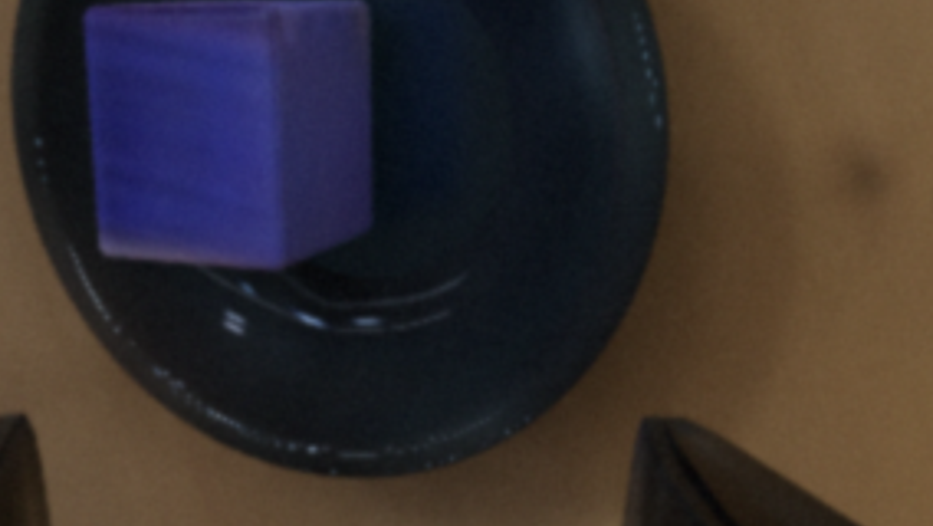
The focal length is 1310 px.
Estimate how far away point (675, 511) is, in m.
0.064
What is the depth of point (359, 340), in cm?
18.6
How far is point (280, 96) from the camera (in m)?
0.154
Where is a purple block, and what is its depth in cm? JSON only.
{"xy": [287, 106], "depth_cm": 15.6}
